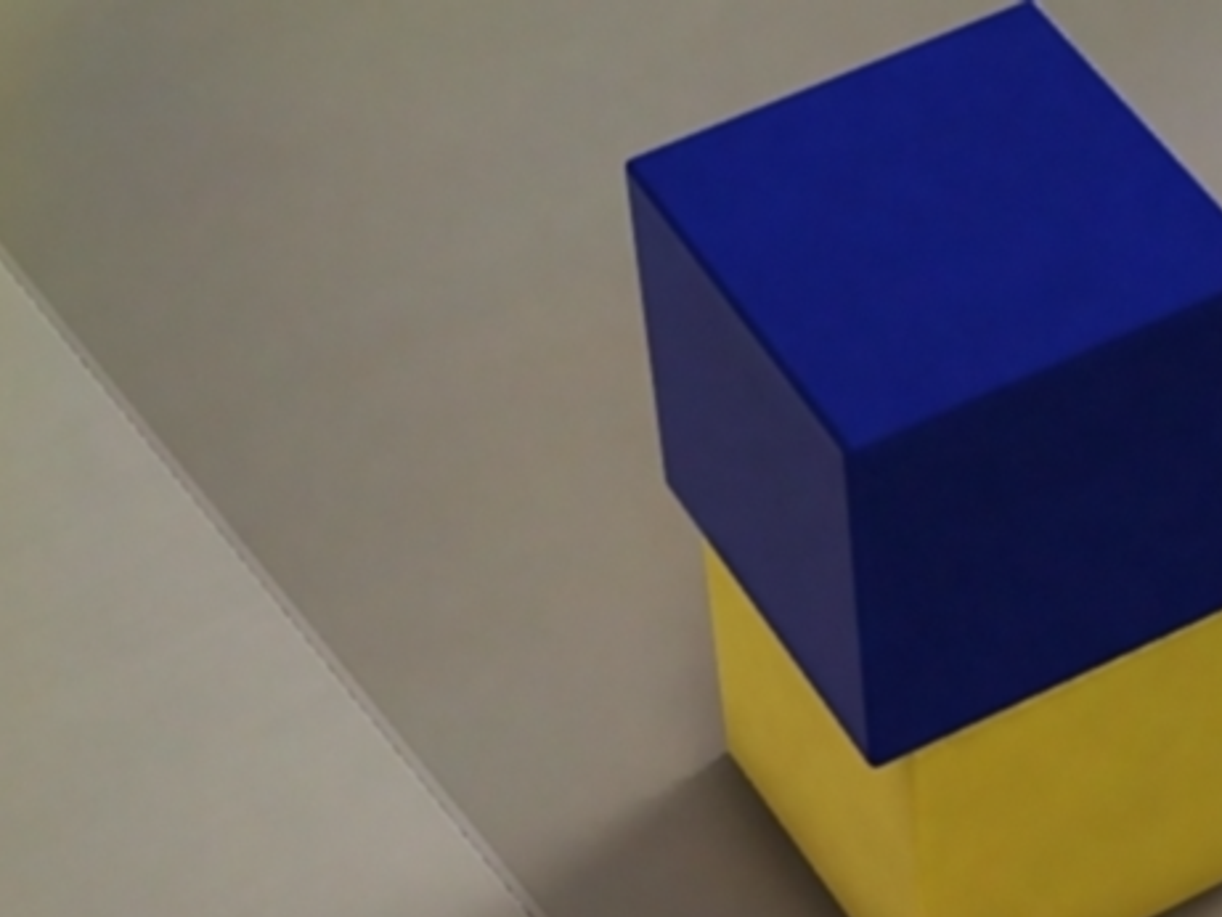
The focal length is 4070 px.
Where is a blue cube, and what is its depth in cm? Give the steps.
Location: (1085, 359)
Endpoints: (835, 77), (1102, 665)
Size in pixels = sqrt((1102 - 835)^2 + (665 - 77)^2) = 646 px
Actual size: about 8.3 cm
Distance from the camera = focal length * actual size / size in pixels = 4070 * 8.3 / 646 = 52.3 cm
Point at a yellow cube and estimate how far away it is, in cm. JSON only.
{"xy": [1111, 746], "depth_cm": 54.4}
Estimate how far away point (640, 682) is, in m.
0.613
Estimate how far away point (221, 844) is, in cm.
59.6
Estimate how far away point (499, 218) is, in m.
0.683
